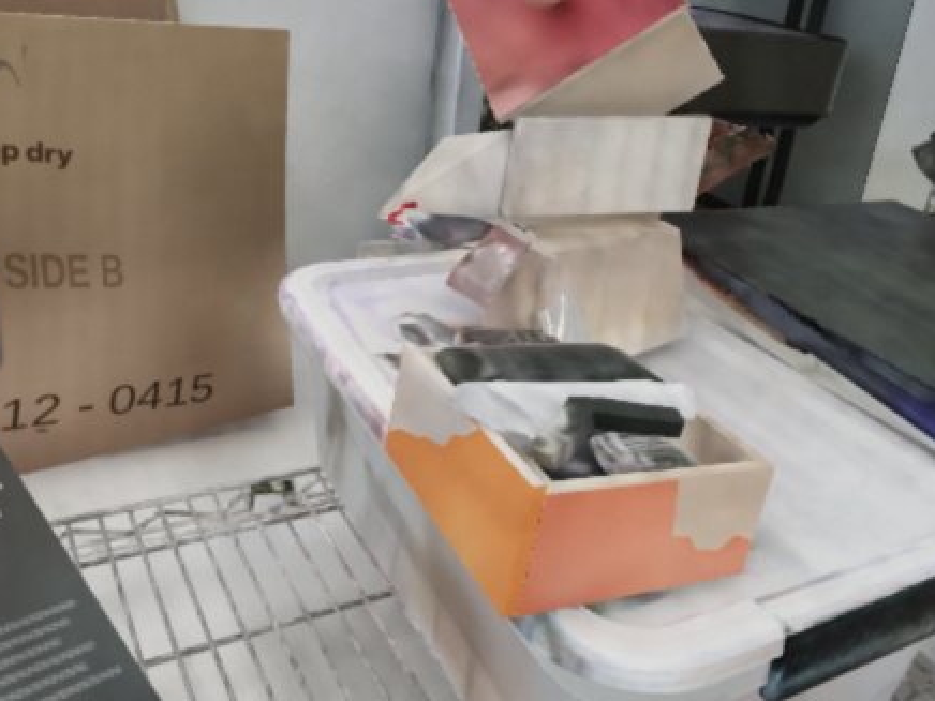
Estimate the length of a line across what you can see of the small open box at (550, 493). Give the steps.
Real span: about 16.8 cm
Edges: (399, 471), (756, 525)
Span in the image = sqrt((756 - 399)^2 + (525 - 471)^2) = 361 px
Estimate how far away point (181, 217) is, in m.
0.926
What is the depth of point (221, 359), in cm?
100.3
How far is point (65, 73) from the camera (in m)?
0.814
